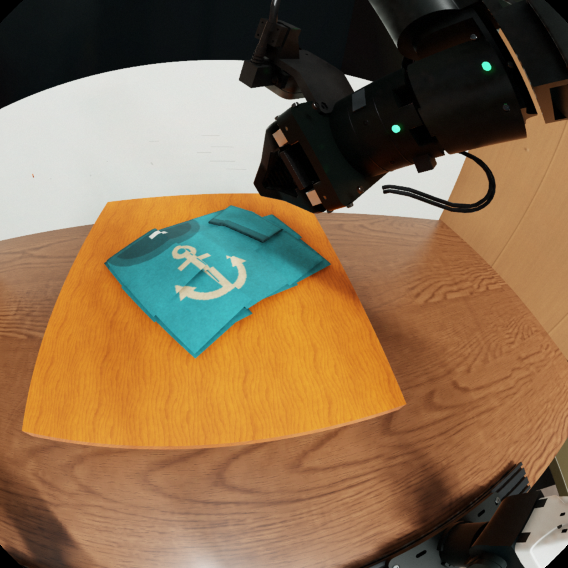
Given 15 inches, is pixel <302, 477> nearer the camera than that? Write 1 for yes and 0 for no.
1

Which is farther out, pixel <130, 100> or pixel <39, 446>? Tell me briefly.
pixel <130, 100>

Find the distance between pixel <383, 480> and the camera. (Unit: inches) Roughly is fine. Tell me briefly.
Its depth is about 10 inches.

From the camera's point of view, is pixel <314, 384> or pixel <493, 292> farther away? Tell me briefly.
I think pixel <493, 292>.

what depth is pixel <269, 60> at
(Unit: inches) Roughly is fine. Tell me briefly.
5 inches or so.

